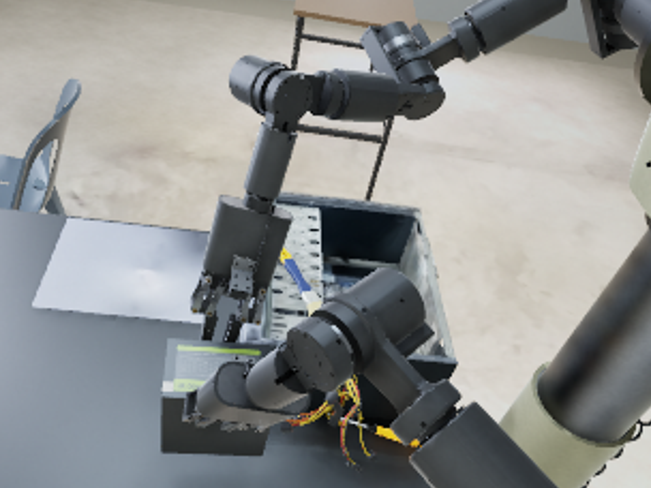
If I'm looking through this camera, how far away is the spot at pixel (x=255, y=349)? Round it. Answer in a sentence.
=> Along the camera's viewing axis, the spot at pixel (x=255, y=349) is 0.81 m out.
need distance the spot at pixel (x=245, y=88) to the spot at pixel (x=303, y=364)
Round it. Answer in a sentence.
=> A string stretched from the spot at pixel (x=245, y=88) to the spot at pixel (x=303, y=364) would measure 0.40 m.
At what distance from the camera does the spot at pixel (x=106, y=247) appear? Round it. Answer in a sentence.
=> The image puts the spot at pixel (x=106, y=247) at a depth of 1.29 m.
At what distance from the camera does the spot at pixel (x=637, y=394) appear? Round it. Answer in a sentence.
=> The image puts the spot at pixel (x=637, y=394) at a depth of 0.81 m.
